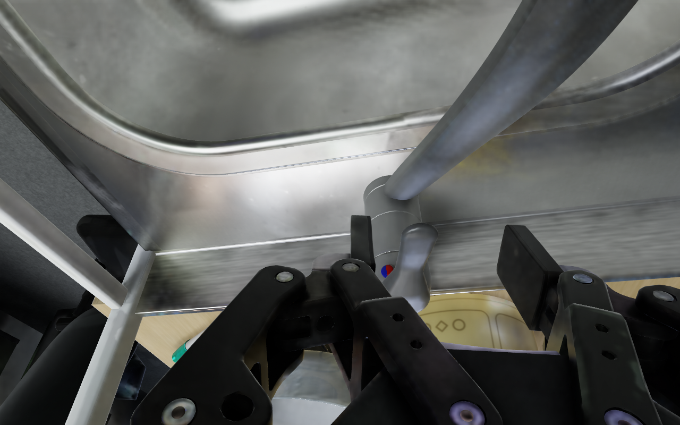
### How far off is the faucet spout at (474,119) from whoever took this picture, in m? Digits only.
0.164

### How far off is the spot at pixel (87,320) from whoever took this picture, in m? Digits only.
1.068

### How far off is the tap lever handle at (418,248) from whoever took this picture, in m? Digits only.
0.225

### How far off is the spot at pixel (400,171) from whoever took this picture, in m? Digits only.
0.266

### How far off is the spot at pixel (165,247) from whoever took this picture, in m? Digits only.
0.431

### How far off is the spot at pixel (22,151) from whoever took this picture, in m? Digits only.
1.625

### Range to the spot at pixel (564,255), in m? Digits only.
0.341

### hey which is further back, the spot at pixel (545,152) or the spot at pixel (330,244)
spot at pixel (330,244)

